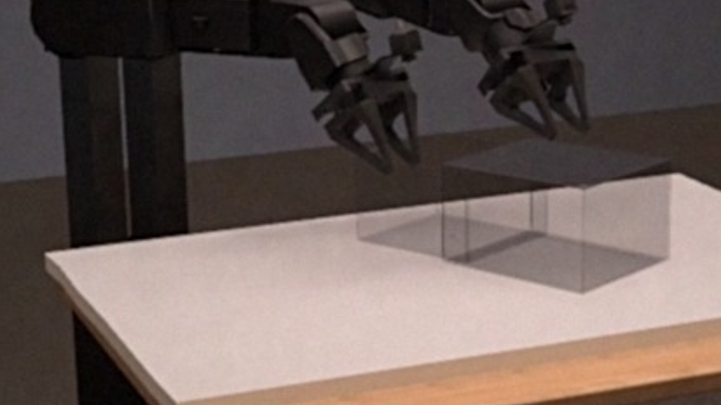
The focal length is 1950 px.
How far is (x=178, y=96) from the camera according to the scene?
2.577m

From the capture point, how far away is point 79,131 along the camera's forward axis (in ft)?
8.306

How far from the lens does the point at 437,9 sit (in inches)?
85.50

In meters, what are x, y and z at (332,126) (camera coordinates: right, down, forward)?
(-0.030, -0.081, 2.077)

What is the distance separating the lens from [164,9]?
218.3cm

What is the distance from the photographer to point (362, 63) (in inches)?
82.00

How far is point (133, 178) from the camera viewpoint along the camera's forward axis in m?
2.631

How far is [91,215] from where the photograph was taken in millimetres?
2546

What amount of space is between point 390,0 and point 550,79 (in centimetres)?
25.3

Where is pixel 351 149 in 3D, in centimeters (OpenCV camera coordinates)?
(-0.9, -5.7, 207.7)

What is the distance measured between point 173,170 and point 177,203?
46 millimetres

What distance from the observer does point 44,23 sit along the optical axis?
2.227 meters

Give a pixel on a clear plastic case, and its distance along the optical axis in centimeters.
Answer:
(522, 234), 198.6 centimeters

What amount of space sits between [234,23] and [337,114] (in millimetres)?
176
